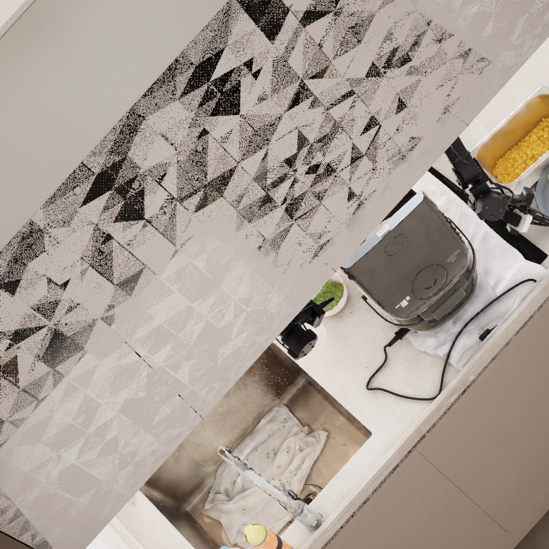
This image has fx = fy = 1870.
What depth does the camera see the black rice cooker at (417, 282) at? Tell me briefly. About 4.22 meters from the camera.
What depth does the camera see pixel (537, 422) at? Tell me briefly. About 4.74 meters from the camera.
What depth does the camera see pixel (465, 266) at? Tell me briefly. About 4.27 meters from the camera.
What depth does the camera see the faucet at (309, 522) at? Tell me briefly. About 4.37 meters from the camera.
What depth does the camera see pixel (71, 158) at? Tell me briefly. About 3.13 meters from the camera.
What depth does the camera see pixel (414, 321) at? Tell me briefly. About 4.37 meters from the camera.
